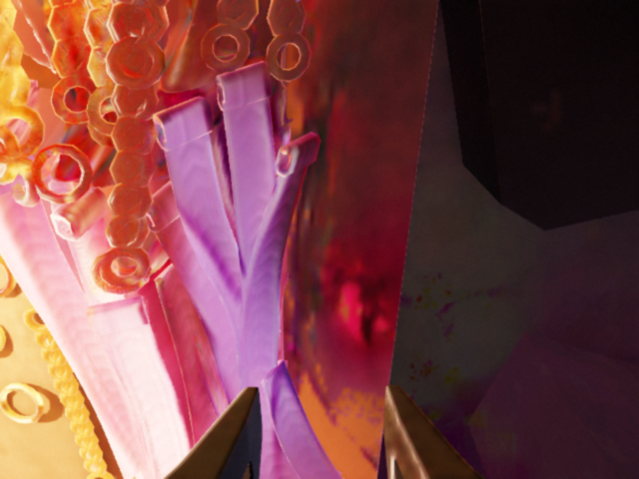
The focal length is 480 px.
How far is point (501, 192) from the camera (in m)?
0.702
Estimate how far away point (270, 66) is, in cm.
17.7
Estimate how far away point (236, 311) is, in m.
0.213
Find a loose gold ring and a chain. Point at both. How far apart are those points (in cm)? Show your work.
Loose gold ring: pixel (22, 420), depth ~ 28.5 cm
Chain: pixel (81, 428), depth ~ 28.8 cm
Gap across the image ~ 3.4 cm
Depth gap = 28.8 - 28.5 = 0.3 cm
Distance = sqrt(gap across the image**2 + depth gap**2) = sqrt(3.4**2 + 0.3**2) = 3.4 cm
